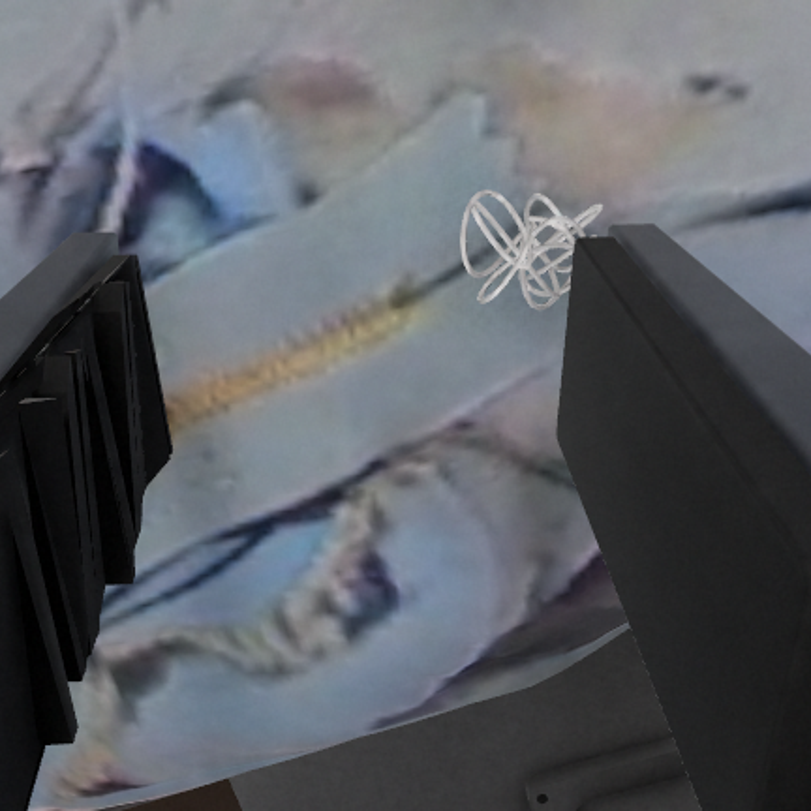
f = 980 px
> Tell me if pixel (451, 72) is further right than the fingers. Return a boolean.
true
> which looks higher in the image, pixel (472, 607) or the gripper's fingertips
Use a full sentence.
In the image, the gripper's fingertips appear higher than pixel (472, 607).
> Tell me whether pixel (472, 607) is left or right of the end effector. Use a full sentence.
To bring the tool in line with pixel (472, 607), nudge it right.
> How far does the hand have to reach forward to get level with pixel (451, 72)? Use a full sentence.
The along-axis distance from the fingertips to pixel (451, 72) works out to 4.9 centimeters.
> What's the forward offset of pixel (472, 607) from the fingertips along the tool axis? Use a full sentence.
The remaining forward travel before the fingers are even with pixel (472, 607) is 2.7 centimeters.
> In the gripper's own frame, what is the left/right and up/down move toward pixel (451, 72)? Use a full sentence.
Aligning the claw with pixel (451, 72) in gripper coordinates takes 1.1 centimeters to the right and 1.6 centimeters up.
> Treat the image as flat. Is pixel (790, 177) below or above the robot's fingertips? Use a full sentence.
Pixel (790, 177) appears above the robot's fingertips in the image.
